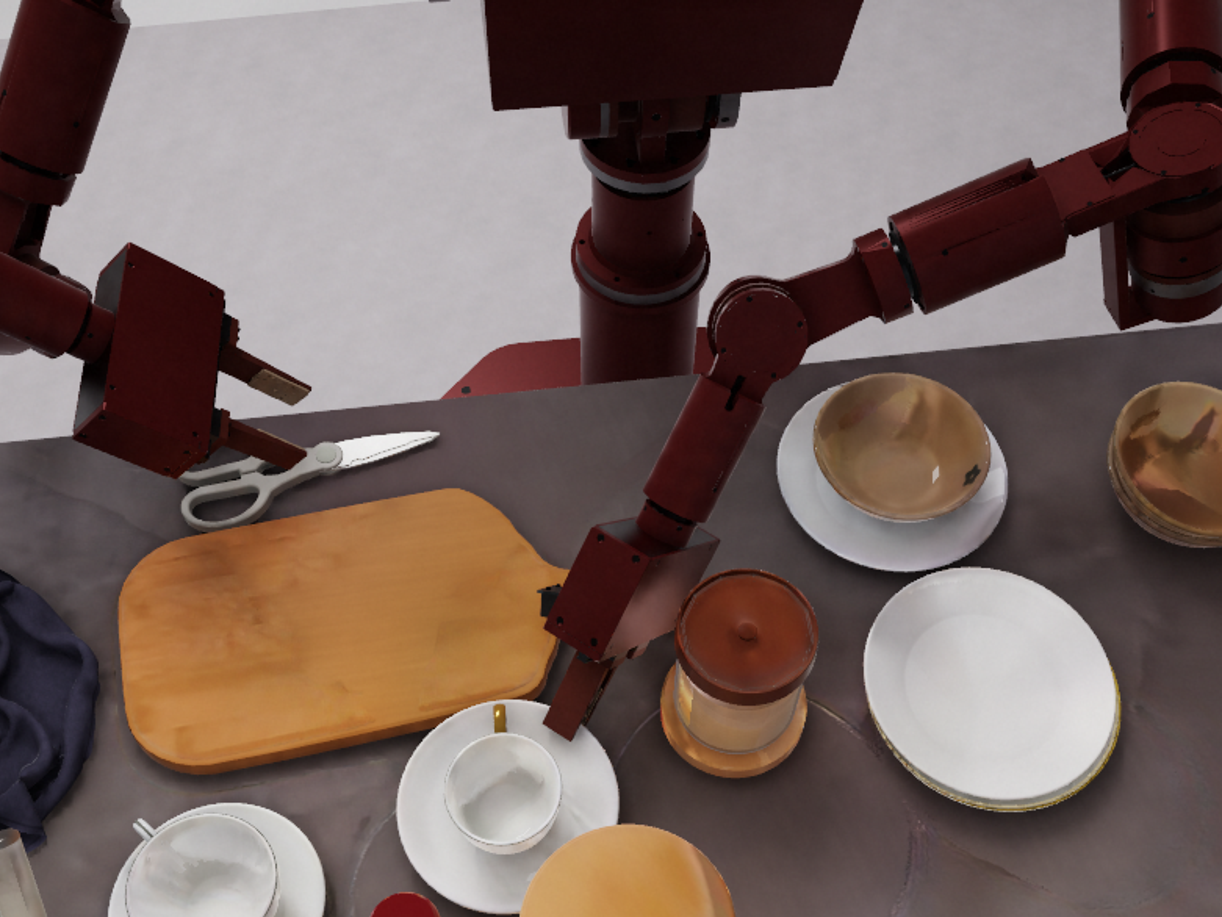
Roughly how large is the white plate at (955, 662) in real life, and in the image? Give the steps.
True span ≈ 17.7 cm
Edge pixels: (898, 592), (1081, 775)
Span in the image = √((1081 − 898)² + (775 − 592)²) = 259 px
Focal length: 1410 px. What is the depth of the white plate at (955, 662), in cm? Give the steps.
Distance = focal length × true span ÷ span in the image = 1410 × 17.7 ÷ 259 = 96.4 cm
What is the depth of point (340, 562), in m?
1.02
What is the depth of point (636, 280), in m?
1.42
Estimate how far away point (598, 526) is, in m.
0.86
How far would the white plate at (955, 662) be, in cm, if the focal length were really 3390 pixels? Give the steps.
Distance = focal length × true span ÷ span in the image = 3390 × 17.7 ÷ 259 = 231.7 cm
